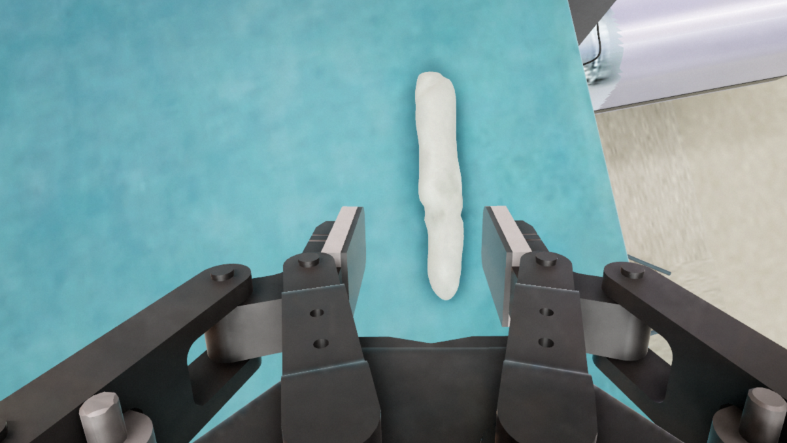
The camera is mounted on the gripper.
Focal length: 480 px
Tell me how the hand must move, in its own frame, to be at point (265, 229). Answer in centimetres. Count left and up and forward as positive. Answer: (8.4, -3.8, 9.8)
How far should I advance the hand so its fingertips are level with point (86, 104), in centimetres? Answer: 12.8
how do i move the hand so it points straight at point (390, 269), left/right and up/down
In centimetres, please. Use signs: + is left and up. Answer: (1.6, -5.8)
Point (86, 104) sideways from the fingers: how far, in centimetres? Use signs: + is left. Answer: 18.7
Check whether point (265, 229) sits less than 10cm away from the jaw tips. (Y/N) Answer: N
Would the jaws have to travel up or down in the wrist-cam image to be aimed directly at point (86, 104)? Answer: up
